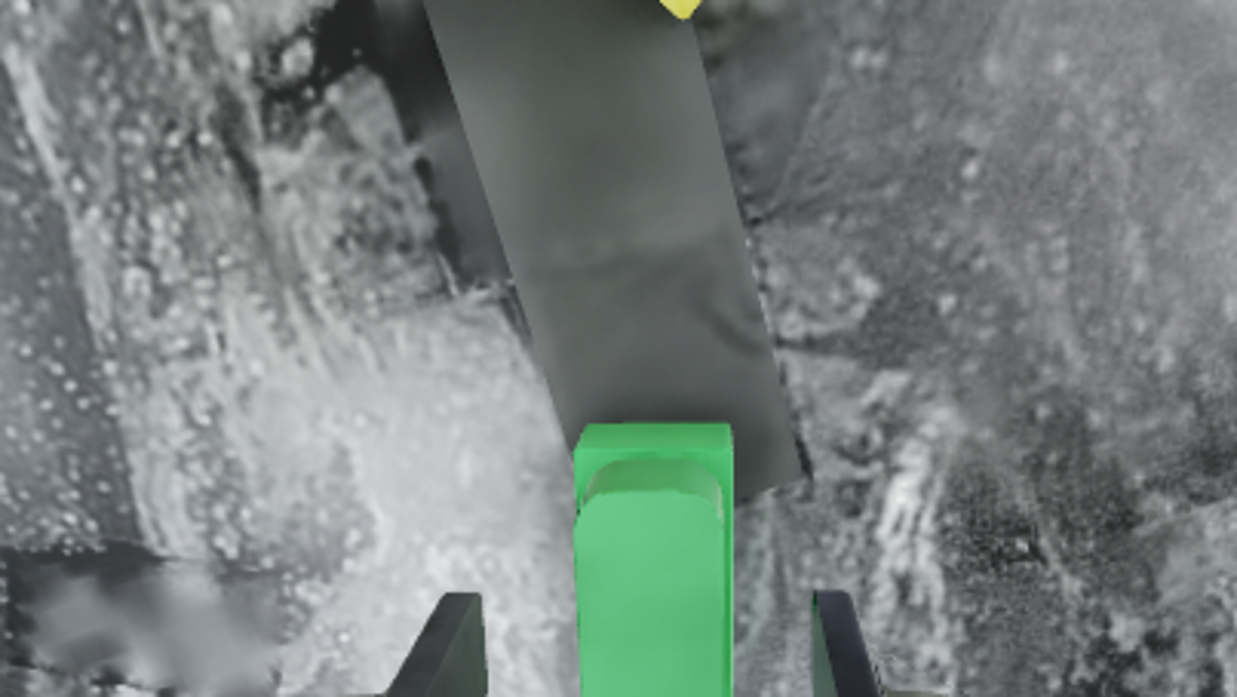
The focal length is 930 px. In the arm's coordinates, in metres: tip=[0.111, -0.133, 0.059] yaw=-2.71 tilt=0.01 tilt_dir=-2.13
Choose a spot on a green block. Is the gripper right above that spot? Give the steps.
Green block: pixel (633, 630)
Going straight down, the gripper lands at: (654, 613)
Offset right in the picture ≈ -0.003 m
Offset up in the picture ≈ -0.003 m
Picture right, in the arm's axes = (cos(yaw), sin(yaw)) = (cos(-2.71), sin(-2.71)) = (-0.908, -0.418)
Picture up, in the arm's axes = (-sin(yaw), cos(yaw)) = (0.418, -0.908)
Move = offset right * picture right + offset up * picture up = -0.003 * (-0.908, -0.418) + (-0.003) * (0.418, -0.908) = (0.001, 0.004) m
Target = tip + move = (0.111, -0.133) + (0.001, 0.004) = (0.112, -0.129) m
Length of the move = sqrt(0.001^2 + 0.004^2) = 0.004 m
Lined up (within 0.02 m)? 0.004 < 0.02, so yes
